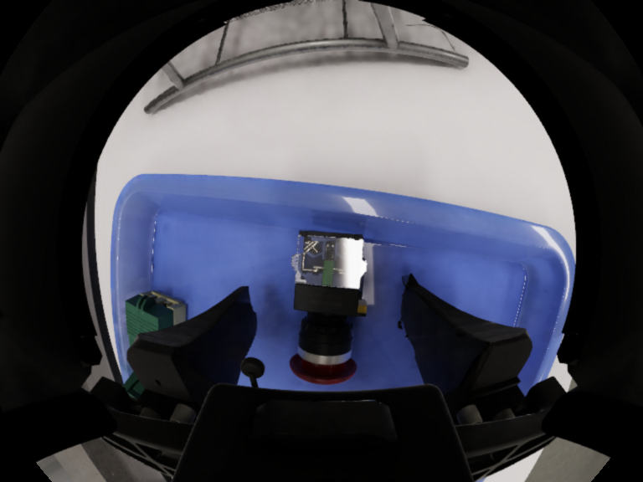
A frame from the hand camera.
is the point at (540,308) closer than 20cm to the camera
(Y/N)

Y

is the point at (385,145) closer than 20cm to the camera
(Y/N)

Y

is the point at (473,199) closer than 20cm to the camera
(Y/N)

Y

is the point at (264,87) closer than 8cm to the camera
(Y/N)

N

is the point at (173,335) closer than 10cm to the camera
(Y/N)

Y

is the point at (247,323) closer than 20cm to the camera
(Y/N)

Y

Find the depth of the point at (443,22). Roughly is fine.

1cm

